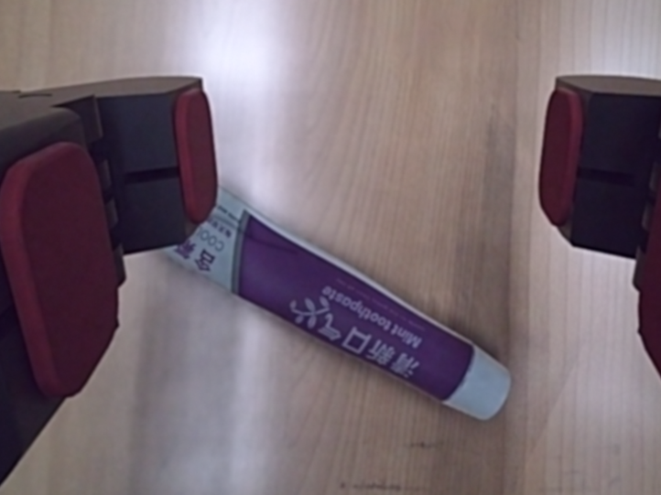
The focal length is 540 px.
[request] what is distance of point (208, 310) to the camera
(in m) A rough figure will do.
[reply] 0.25 m from the camera.
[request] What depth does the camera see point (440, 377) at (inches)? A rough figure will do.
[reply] 9 in or so.
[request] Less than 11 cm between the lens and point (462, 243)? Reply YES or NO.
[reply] NO.
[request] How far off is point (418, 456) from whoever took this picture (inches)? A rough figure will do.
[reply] About 10 in from the camera.
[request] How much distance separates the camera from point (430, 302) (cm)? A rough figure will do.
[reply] Point (430, 302) sits about 26 cm away.
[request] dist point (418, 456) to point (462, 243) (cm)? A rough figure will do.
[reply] Roughly 10 cm in a straight line.
